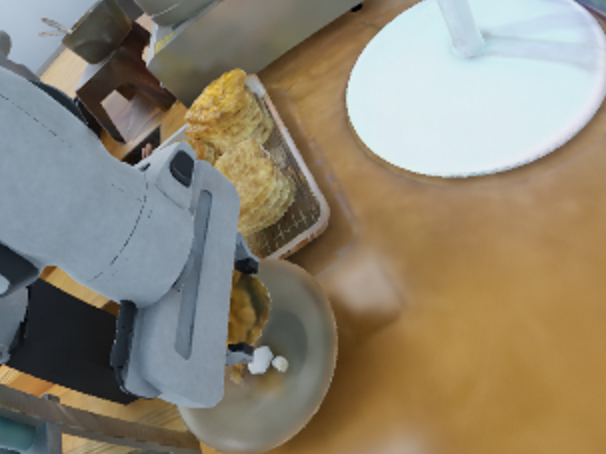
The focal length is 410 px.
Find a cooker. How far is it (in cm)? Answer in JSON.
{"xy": [237, 29], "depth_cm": 70.5}
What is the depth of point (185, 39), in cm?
68.3
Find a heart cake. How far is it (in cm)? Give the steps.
Location: (223, 103)
Endpoints: (191, 123), (245, 80)
Size in the image = √((245 - 191)² + (123 - 80)²) = 69 px
Physical size ≈ 11.2 cm
Depth = focal length · physical size / size in the image = 410 · 11.2 / 69 = 66.6 cm
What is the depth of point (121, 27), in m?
0.865
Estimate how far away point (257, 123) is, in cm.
62.1
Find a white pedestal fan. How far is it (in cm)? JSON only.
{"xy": [429, 95], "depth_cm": 51.0}
